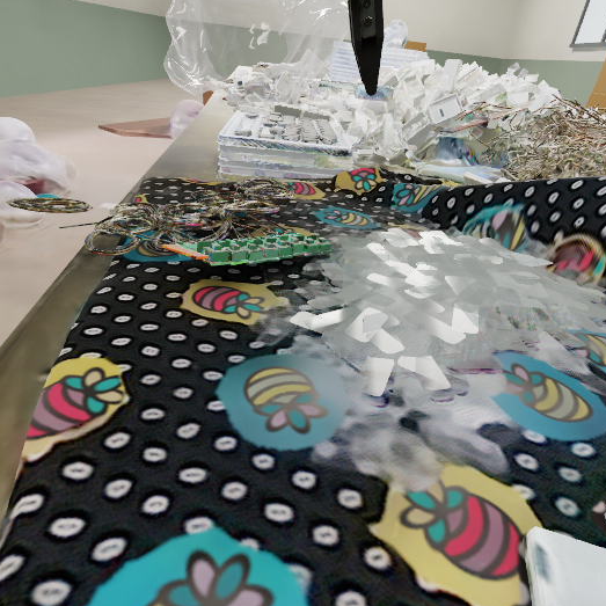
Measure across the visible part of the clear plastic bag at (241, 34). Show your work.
Actual size ≈ 21.5 cm
Edge pixels: (170, 6), (323, 68)
Size in pixels = √((323 − 170)² + (68 − 6)²) = 165 px
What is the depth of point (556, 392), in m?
0.12
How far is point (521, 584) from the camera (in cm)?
7.8
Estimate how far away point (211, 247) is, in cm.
14.7
